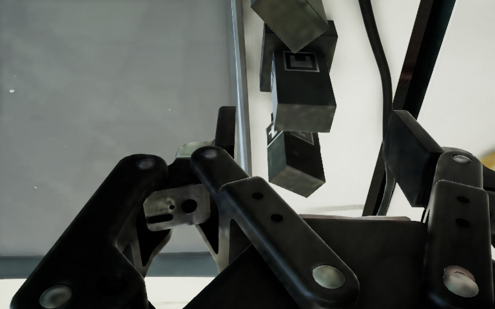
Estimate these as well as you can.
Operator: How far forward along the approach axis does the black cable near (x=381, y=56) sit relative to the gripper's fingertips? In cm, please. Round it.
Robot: 9cm
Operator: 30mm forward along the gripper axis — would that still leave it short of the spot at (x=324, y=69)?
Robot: Yes
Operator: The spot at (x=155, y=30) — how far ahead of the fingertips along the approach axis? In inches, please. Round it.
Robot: 4in
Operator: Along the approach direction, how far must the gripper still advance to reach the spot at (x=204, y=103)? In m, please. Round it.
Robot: 0.11m
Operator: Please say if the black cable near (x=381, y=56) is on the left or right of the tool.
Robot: Right
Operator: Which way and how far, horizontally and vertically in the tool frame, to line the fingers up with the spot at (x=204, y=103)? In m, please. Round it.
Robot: Left 0.06m and down 0.04m
